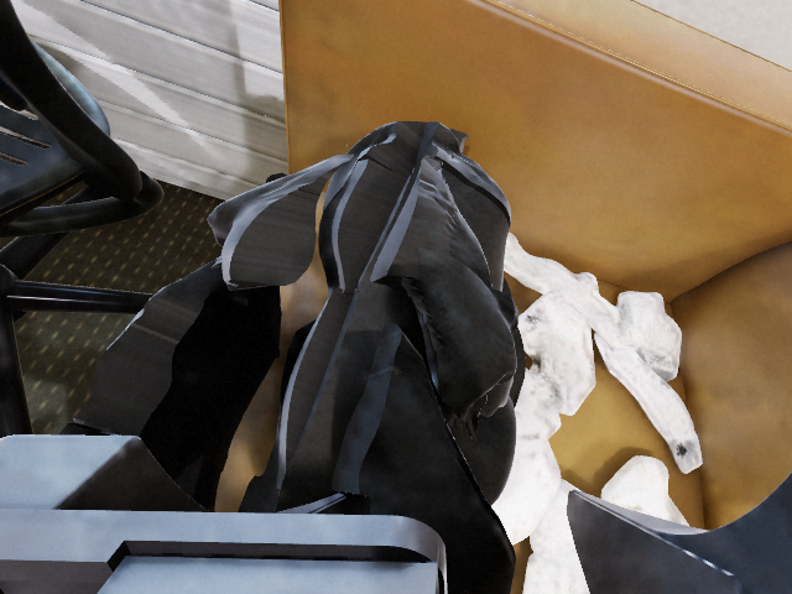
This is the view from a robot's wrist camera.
With the gripper as reference, the white sock at (594, 313) sits to the right.
The alignment correction needed for the black office chair at (0, 42) in the gripper's own frame is 0.278 m left and 0.169 m up.
In camera coordinates, the white sock at (594, 313) has a depth of 0.443 m.
To be level with the black office chair at (0, 42), the gripper must still advance 0.163 m.
